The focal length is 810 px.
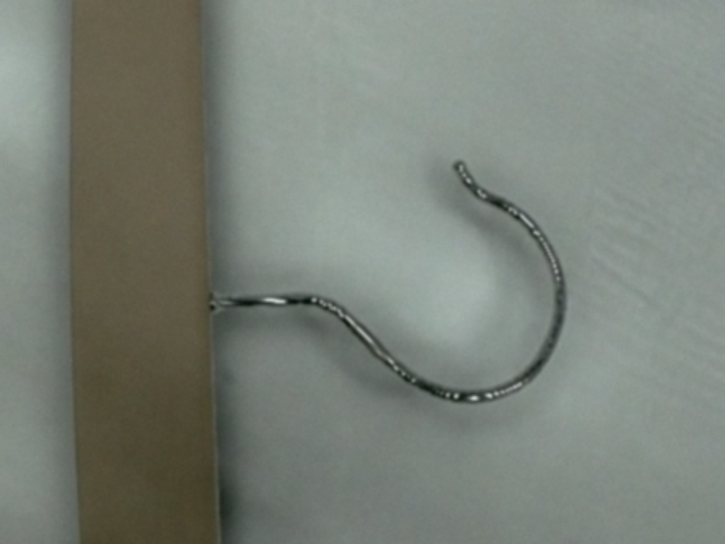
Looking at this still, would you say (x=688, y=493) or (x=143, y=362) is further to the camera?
(x=688, y=493)

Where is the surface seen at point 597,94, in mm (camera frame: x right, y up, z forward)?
(62, 44, 200)

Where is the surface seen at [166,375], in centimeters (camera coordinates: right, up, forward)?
(-3.8, -2.1, 15.7)

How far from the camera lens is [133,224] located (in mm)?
157

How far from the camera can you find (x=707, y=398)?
20.3 cm

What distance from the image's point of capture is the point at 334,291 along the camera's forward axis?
18.2 cm

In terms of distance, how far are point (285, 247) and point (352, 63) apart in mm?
46

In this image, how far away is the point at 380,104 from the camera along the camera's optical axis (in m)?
0.187

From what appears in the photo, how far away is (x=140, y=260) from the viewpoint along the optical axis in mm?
157

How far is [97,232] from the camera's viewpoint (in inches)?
6.12

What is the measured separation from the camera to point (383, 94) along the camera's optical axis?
7.38 inches

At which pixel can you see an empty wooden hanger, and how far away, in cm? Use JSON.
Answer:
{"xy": [143, 539], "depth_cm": 15.4}

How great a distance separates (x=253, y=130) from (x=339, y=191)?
2.4cm

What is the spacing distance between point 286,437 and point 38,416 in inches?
2.16

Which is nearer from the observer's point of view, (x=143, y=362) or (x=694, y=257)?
(x=143, y=362)

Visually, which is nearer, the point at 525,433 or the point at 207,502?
the point at 207,502

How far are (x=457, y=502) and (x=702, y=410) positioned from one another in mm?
71

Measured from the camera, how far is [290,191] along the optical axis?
181mm
